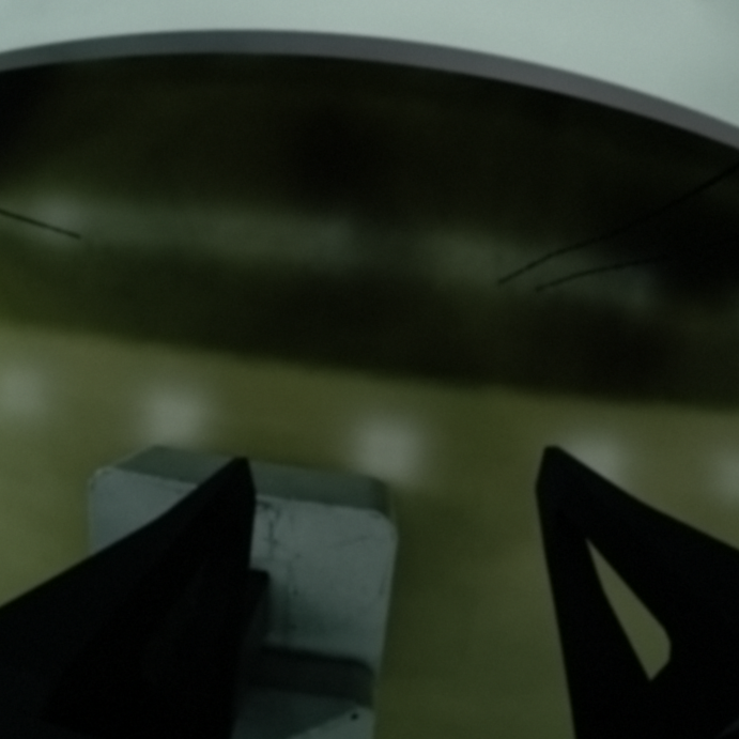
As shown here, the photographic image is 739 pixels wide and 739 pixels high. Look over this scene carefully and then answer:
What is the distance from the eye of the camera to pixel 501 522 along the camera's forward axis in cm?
96.0

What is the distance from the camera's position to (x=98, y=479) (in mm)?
714

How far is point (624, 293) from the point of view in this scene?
0.931 meters

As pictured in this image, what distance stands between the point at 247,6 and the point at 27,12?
14.2 centimetres

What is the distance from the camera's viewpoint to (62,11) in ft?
0.616

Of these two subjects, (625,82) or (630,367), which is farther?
(630,367)

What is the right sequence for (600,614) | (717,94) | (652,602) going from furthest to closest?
1. (717,94)
2. (600,614)
3. (652,602)

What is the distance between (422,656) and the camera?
0.980 meters

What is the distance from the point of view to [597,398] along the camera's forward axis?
37.17 inches

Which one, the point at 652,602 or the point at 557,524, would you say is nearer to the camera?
the point at 652,602

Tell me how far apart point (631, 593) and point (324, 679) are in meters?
0.733

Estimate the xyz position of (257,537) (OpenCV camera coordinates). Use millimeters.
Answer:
(-169, 253, 717)

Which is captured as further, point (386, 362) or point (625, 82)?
point (386, 362)

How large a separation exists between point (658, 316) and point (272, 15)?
3.254ft

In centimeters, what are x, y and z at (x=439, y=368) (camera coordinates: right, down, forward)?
(13.1, -0.2, 94.1)

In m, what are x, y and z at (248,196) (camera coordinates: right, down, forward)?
(-0.238, -0.334, 0.920)

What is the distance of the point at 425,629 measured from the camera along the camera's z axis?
0.975 metres

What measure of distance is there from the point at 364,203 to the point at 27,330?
2.580ft

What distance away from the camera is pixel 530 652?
0.981 m

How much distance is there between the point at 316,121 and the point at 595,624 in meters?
0.999

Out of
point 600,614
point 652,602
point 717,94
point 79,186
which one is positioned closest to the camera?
point 652,602

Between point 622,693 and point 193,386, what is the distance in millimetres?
953

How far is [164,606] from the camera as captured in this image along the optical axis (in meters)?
0.066
